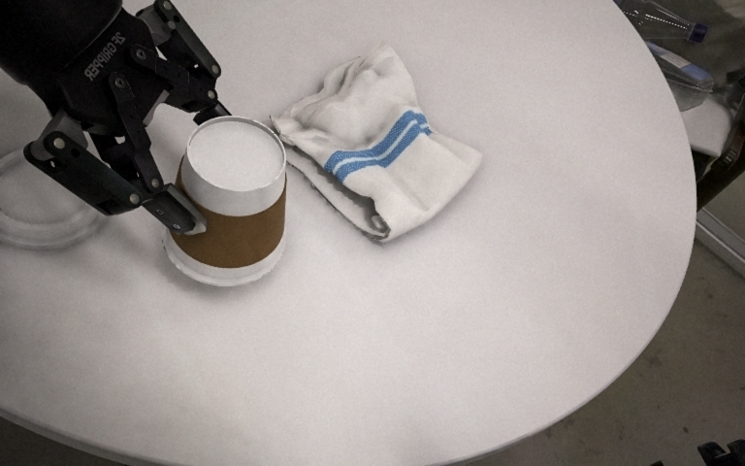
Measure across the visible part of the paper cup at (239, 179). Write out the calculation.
True size ≈ 11.5 cm
Edge pixels: (209, 284), (257, 121)
Size in pixels = sqrt((257 - 209)^2 + (284 - 121)^2) = 170 px
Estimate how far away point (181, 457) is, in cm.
39.9
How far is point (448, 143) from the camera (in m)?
0.590
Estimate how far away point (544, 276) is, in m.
0.561
